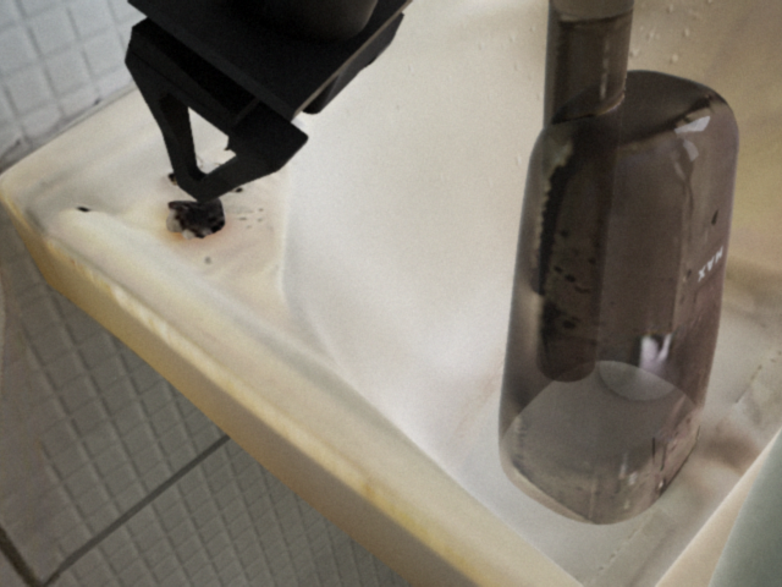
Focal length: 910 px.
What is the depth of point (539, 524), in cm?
50.0
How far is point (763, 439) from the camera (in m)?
0.542
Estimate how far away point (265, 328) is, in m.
0.369
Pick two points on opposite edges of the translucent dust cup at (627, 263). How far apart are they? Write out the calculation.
Actual size ≈ 10.2 cm
Opposite edges: (516, 251), (725, 275)
Apparent size = √((725 − 516)² + (275 − 251)²) = 210 px
